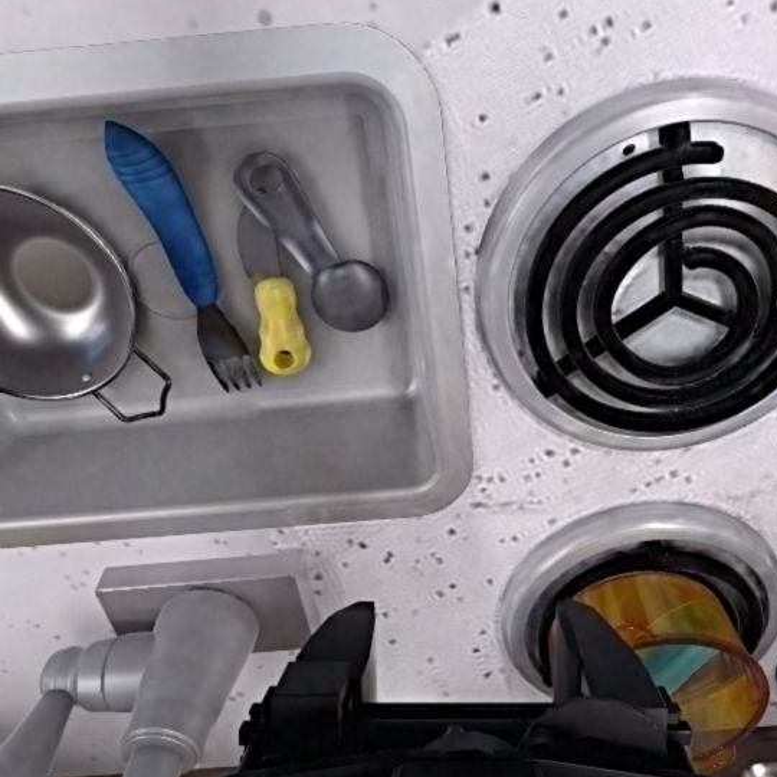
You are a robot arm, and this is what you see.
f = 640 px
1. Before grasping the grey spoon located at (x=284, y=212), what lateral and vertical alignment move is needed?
left: 7.6cm; up: 13.8cm
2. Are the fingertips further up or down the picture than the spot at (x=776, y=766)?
up
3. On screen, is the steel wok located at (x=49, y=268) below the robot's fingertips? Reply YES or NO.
NO
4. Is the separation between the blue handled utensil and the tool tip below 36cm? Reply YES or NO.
YES
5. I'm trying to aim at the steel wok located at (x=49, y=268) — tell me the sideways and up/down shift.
left: 18.6cm; up: 11.5cm
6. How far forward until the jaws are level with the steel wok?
11.3cm
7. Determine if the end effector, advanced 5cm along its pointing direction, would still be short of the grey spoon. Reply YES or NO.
YES
